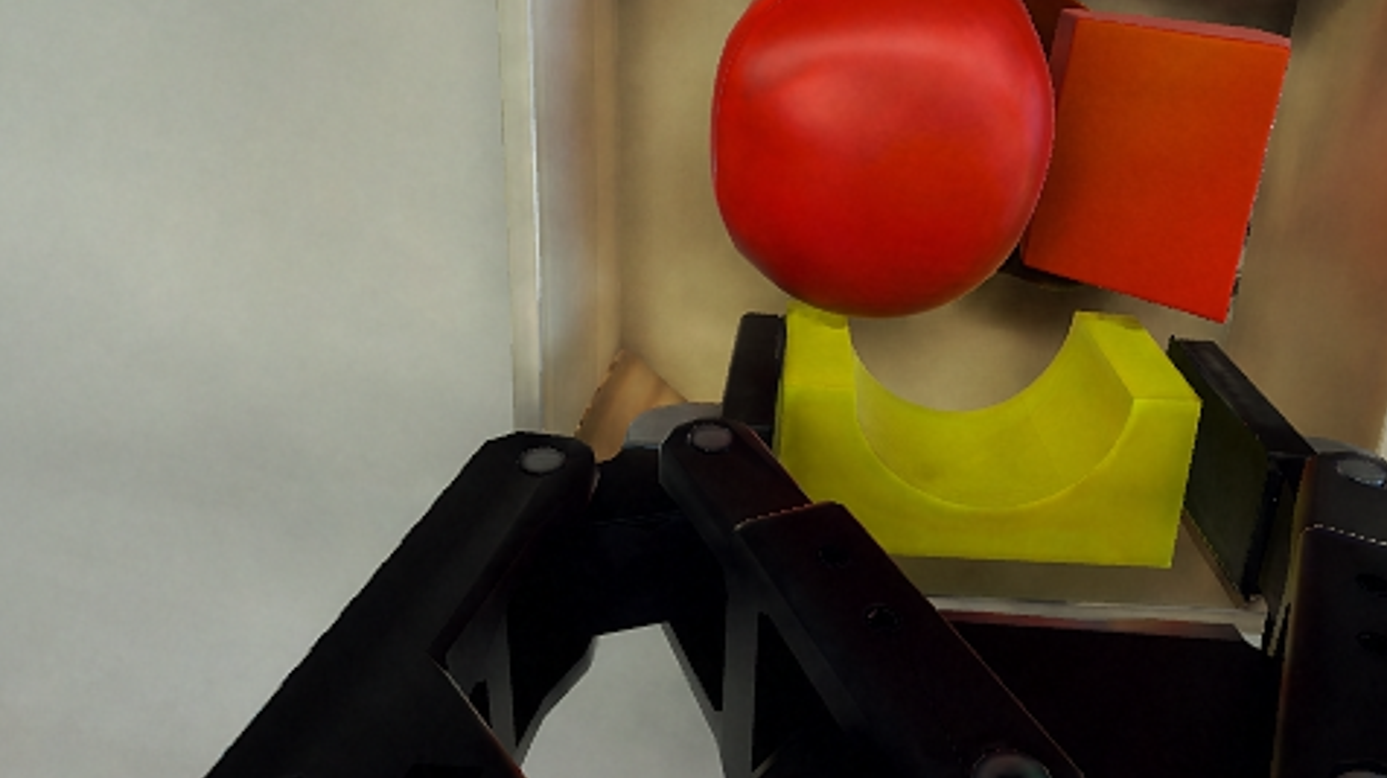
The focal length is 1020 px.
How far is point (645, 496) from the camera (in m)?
0.116
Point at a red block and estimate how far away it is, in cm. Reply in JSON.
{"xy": [1178, 199], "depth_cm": 14.9}
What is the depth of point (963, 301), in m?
0.205
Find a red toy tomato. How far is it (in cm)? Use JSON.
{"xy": [823, 138], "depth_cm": 13.6}
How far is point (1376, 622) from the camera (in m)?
0.089
